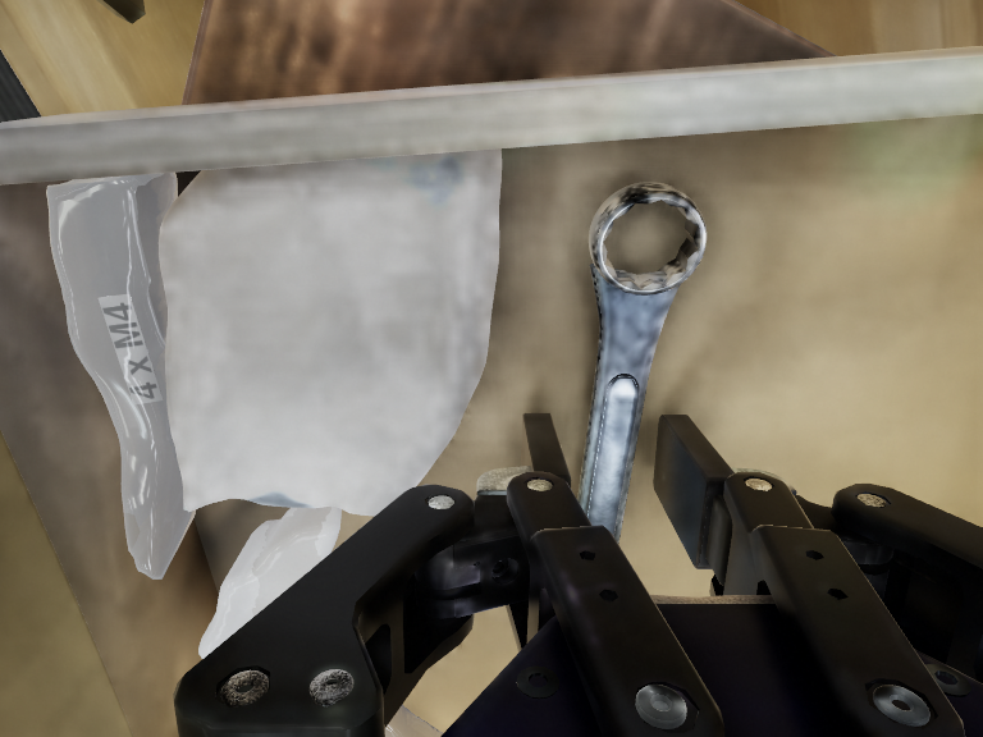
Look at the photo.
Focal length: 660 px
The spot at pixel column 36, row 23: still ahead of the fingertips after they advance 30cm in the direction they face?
Nope.
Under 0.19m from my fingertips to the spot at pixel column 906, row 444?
Yep.
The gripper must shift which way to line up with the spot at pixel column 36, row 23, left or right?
Left.
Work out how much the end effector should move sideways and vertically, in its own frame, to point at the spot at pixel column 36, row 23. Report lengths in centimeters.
20.9cm left, then 12.2cm up.
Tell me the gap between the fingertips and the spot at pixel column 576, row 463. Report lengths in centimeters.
1.0cm.
